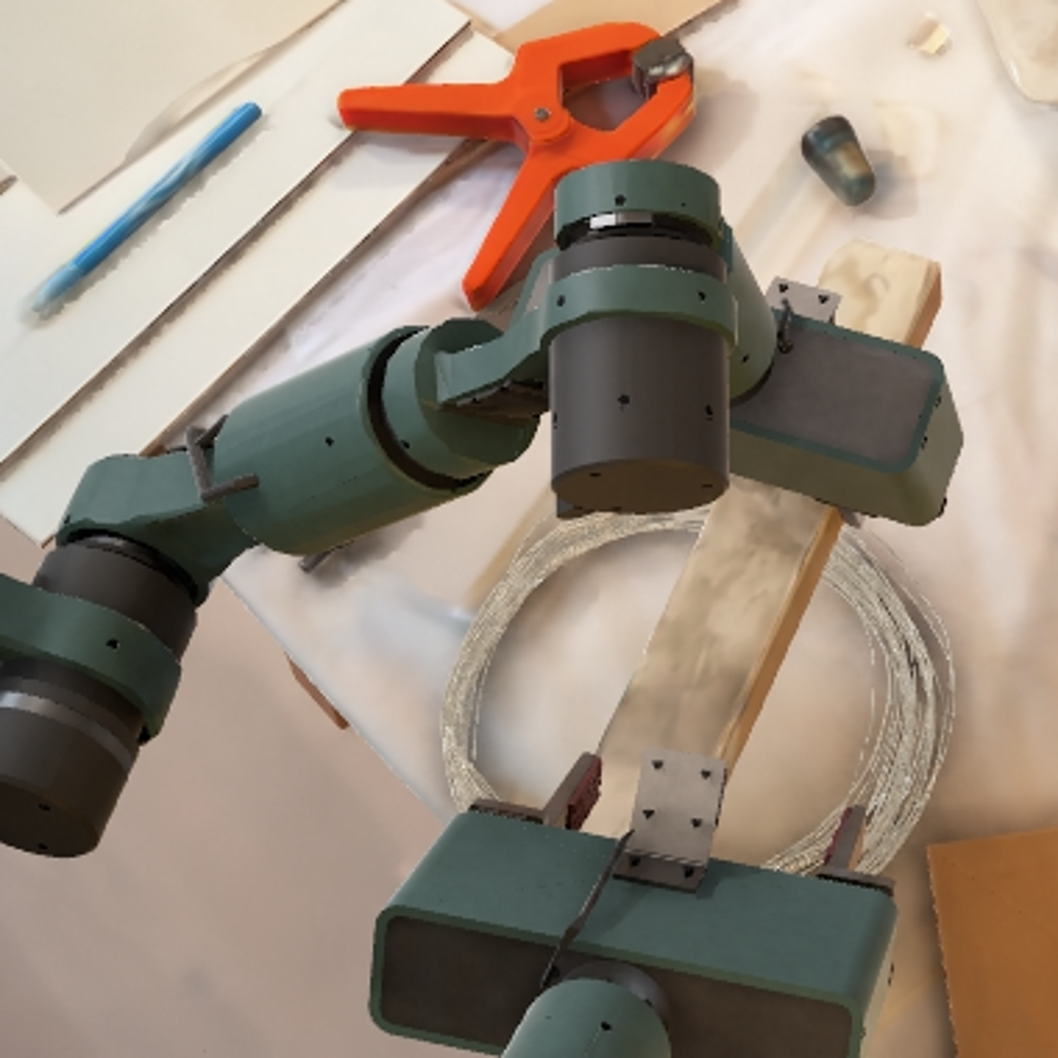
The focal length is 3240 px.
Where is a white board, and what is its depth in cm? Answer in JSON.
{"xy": [18, 491], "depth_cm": 137.1}
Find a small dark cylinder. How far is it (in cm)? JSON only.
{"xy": [831, 140], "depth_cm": 143.7}
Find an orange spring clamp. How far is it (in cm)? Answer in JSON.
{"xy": [438, 112], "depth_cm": 144.1}
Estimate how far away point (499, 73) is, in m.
1.48
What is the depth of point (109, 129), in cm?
146.1
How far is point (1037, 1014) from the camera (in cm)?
124.1
